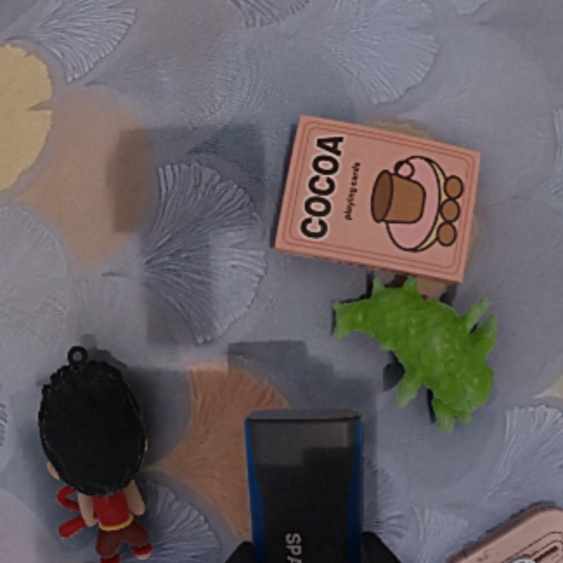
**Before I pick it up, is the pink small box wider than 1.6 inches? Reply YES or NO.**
YES

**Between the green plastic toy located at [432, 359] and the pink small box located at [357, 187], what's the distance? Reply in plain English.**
roughly 2.0 inches

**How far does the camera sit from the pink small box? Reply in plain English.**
Its depth is about 5.4 inches.

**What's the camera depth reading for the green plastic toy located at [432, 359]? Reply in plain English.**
Roughly 5.4 inches.

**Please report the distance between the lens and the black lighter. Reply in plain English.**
The depth is 3.9 inches.

